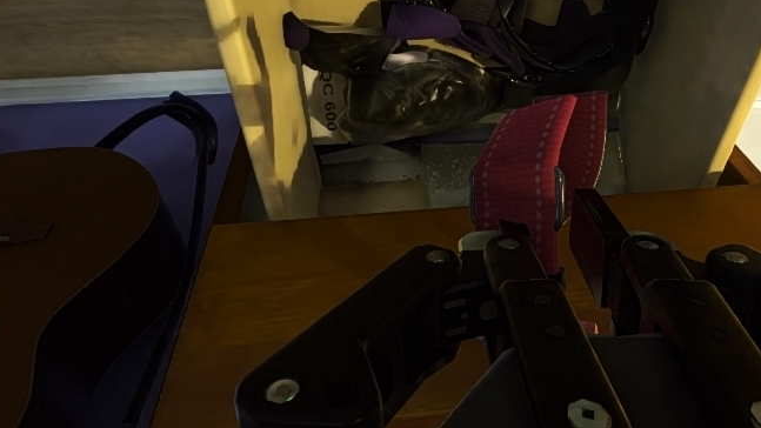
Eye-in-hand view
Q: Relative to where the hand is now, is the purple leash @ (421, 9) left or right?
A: left
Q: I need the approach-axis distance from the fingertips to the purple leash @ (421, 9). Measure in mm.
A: 242 mm
